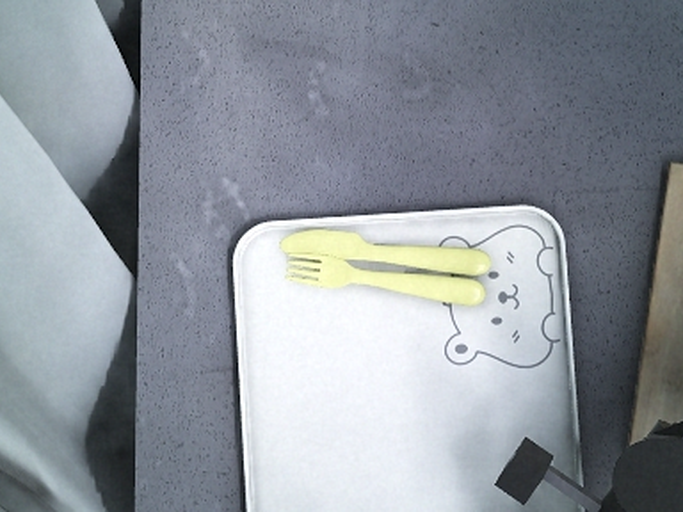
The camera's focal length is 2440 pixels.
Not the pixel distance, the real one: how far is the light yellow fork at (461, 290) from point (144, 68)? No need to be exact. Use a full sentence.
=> The segment joining the light yellow fork at (461, 290) and point (144, 68) has a length of 1 foot.
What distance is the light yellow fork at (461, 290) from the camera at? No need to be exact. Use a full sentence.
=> The distance between the lens and the light yellow fork at (461, 290) is 6 feet.
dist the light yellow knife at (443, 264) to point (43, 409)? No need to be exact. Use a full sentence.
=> The vector from the light yellow knife at (443, 264) to point (43, 409) has a length of 1 foot.
